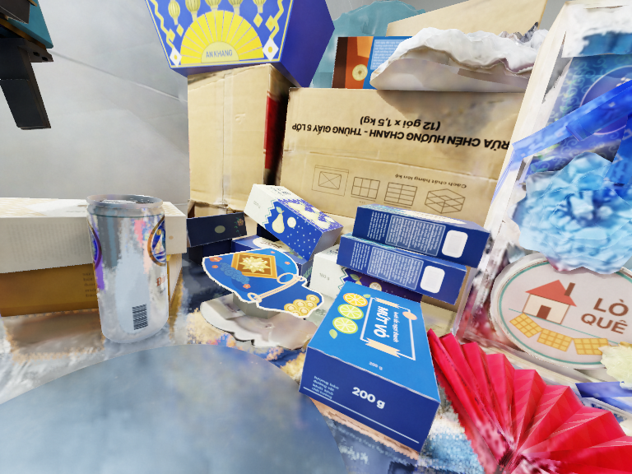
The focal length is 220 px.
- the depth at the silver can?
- Looks like 0.183 meters.
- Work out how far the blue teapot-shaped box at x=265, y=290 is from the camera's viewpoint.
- The camera is 0.239 meters from the blue teapot-shaped box at x=265, y=290.
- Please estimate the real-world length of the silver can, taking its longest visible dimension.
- Maybe 0.140 meters.
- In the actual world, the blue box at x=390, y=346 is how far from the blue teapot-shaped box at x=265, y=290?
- Best guess: 0.135 meters.
